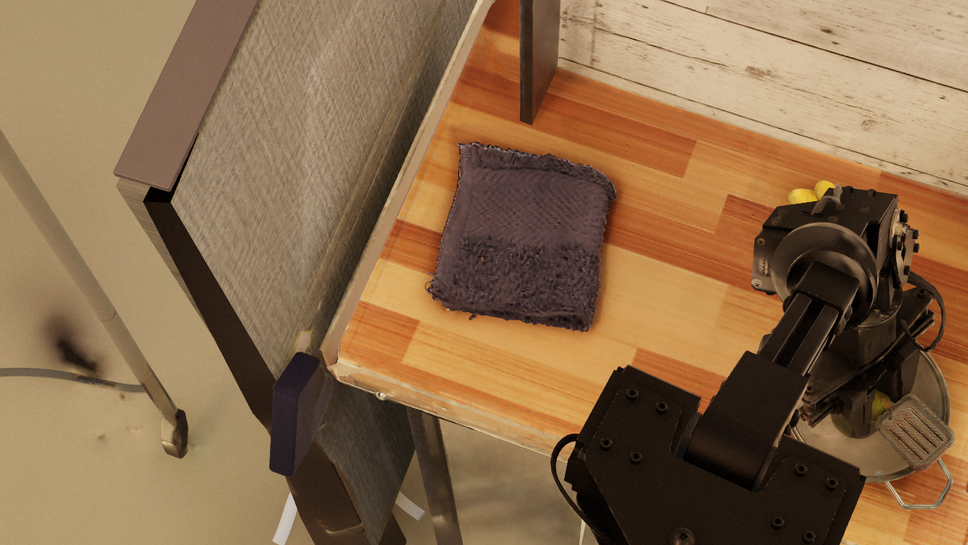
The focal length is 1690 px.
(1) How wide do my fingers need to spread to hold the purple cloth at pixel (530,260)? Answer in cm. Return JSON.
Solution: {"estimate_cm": 9.9}
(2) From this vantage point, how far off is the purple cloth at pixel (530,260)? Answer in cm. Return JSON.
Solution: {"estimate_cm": 105.3}
